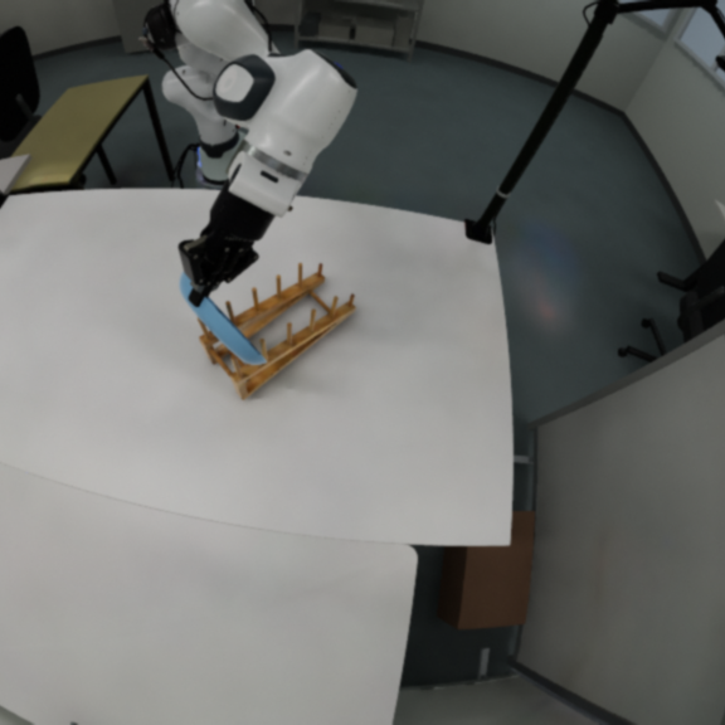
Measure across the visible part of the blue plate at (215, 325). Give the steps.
Physical size: about 17.2 cm
Opposite edges: (178, 282), (258, 364)
Size in the image = sqrt((258 - 178)^2 + (364 - 282)^2) = 115 px
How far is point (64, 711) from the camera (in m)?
0.490
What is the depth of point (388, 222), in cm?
96.2
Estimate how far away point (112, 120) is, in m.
1.234
